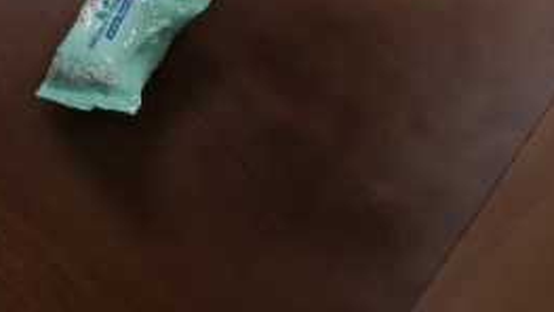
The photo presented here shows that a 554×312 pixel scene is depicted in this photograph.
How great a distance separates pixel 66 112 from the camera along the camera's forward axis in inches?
15.21

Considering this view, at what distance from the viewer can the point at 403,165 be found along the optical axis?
0.426 metres

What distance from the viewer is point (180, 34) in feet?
1.398

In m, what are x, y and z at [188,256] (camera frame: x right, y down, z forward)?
(-0.057, 0.064, 0.369)

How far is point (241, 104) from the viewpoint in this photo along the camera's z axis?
0.416m

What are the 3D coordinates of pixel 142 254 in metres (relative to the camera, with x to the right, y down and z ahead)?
(-0.086, 0.062, 0.363)

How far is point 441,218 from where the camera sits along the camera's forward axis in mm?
417

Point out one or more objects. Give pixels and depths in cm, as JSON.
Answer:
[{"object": "light turquoise wrapped packet", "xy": [123, 41], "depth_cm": 36.9}]

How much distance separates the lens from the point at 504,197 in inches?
15.32

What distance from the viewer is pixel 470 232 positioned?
398mm

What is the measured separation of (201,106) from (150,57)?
0.051 meters

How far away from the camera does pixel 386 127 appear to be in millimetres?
434

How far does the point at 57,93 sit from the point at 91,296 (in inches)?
5.07
